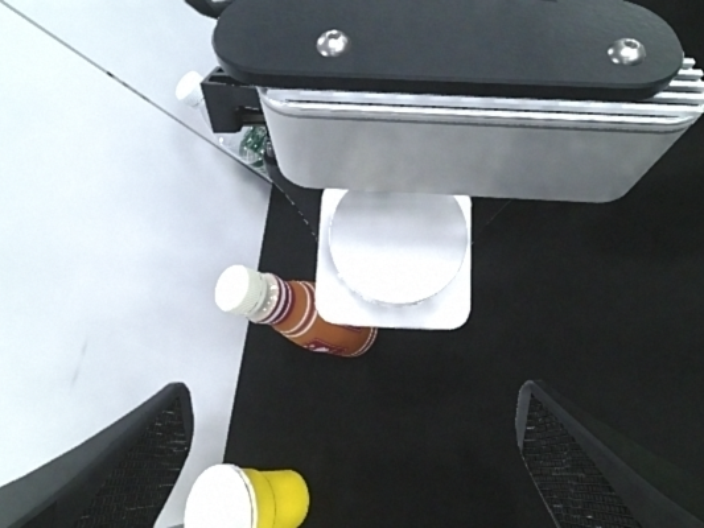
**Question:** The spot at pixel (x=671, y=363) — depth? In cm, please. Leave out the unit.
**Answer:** 25.6

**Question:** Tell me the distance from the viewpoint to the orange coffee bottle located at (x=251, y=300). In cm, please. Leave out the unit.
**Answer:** 26.2

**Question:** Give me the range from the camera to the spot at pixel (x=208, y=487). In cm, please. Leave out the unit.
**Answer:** 34.0

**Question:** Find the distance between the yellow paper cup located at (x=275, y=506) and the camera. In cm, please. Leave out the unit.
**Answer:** 32.4

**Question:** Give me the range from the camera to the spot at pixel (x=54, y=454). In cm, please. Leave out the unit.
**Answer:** 31.1

